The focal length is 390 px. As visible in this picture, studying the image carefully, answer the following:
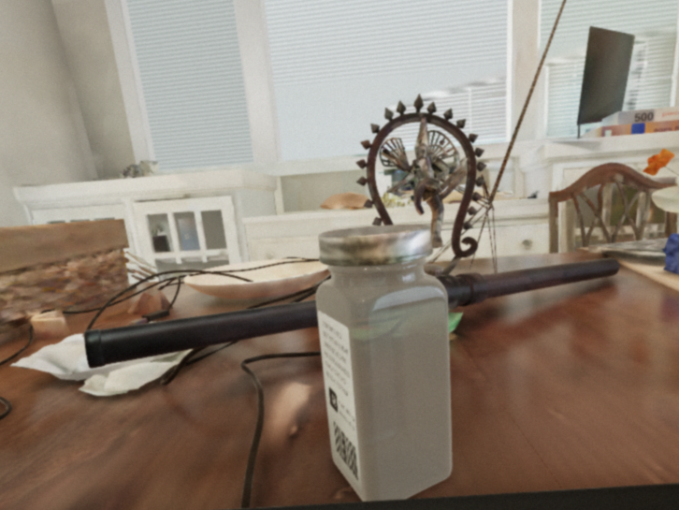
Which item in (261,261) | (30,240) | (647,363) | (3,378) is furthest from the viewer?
(261,261)

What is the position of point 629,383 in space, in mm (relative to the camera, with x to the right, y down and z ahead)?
(179, 79, 215)

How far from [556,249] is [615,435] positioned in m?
1.31

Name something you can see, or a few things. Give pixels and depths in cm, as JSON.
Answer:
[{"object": "flat patterned slab", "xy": [639, 251], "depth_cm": 56.9}, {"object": "chair", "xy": [623, 177], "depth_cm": 125.3}, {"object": "glass jar", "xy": [401, 366], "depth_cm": 13.7}, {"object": "long black rod", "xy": [294, 316], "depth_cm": 26.0}, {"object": "spiky dark sculpture", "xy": [423, 169], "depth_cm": 42.7}]

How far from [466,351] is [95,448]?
0.24 metres

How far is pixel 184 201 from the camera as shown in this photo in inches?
76.10

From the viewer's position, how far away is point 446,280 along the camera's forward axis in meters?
0.33

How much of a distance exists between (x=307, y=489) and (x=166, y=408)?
0.13 m

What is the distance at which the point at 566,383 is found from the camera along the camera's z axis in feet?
0.73

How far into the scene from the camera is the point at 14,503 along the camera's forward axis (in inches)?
6.88

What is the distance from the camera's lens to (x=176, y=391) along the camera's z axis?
27.3 centimetres

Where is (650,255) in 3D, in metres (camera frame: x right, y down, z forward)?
(0.478, 0.002, 0.553)

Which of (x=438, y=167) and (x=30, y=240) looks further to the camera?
(x=30, y=240)

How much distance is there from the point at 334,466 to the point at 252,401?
0.296 ft

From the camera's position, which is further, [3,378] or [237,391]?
[3,378]

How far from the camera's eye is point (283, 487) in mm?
163

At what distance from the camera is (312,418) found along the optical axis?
217 mm

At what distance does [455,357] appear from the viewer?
0.28m
